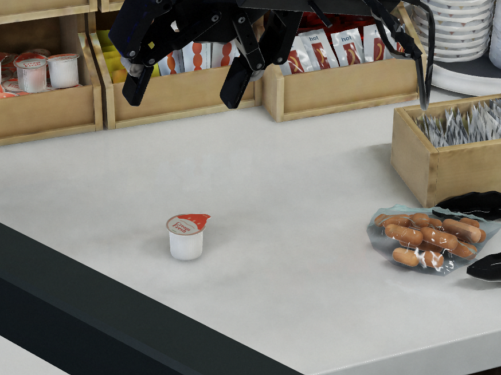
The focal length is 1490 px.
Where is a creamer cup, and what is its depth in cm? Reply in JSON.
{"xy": [188, 234], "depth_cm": 127.6}
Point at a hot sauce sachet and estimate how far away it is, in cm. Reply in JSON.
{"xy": [314, 39], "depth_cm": 153.0}
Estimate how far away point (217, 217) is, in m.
1.355
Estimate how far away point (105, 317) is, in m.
0.488
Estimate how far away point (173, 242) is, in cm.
128.8
